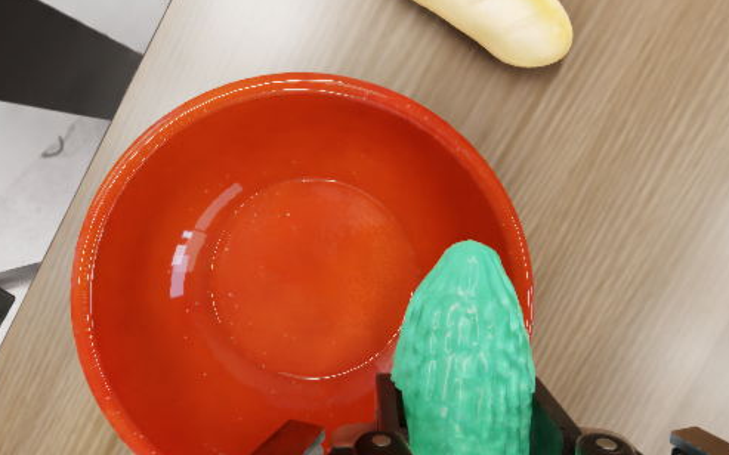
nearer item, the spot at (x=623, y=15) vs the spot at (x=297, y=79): spot at (x=297, y=79)
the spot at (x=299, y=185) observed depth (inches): 8.9
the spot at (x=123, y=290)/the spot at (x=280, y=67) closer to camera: spot at (x=123, y=290)
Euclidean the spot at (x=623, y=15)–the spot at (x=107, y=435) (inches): 11.6
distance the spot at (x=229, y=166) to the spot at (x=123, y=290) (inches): 2.4
